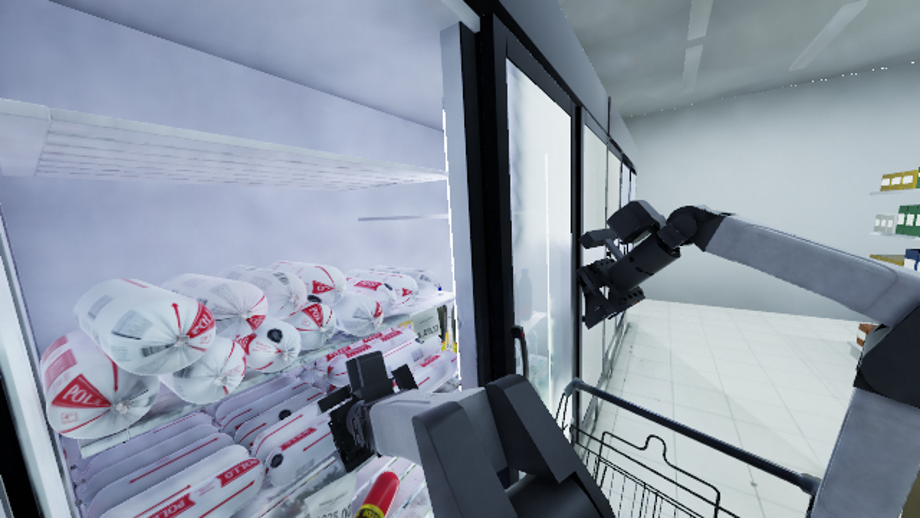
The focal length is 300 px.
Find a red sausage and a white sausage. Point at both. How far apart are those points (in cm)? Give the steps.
Red sausage: at (375, 500), depth ~ 67.7 cm
White sausage: at (314, 448), depth ~ 53.6 cm
Gap in the image plane ~ 21.7 cm
Depth gap = 67.7 - 53.6 = 14.1 cm
Total distance = sqrt(gap in the image plane**2 + depth gap**2) = sqrt(21.7**2 + 14.1**2) = 25.9 cm
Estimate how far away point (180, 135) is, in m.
0.324
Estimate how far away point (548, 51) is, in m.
0.920
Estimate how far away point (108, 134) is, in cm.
30.2
